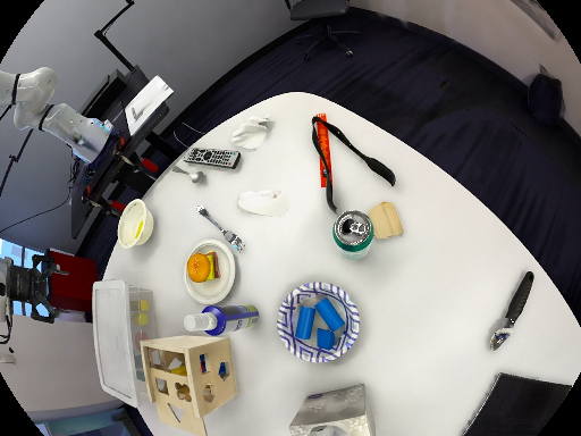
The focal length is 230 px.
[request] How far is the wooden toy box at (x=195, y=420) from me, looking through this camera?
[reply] approx. 27.1 cm
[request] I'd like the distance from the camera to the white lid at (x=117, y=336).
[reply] approx. 39.2 cm
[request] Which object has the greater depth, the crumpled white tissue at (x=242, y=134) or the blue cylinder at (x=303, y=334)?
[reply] the crumpled white tissue
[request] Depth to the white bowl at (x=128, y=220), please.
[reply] approx. 61.1 cm
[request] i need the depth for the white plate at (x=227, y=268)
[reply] approx. 49.0 cm
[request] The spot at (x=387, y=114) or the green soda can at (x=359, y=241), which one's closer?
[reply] the green soda can at (x=359, y=241)
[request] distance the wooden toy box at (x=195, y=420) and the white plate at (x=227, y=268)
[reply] approx. 34.0 cm
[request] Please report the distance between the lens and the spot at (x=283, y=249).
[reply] approx. 47.1 cm
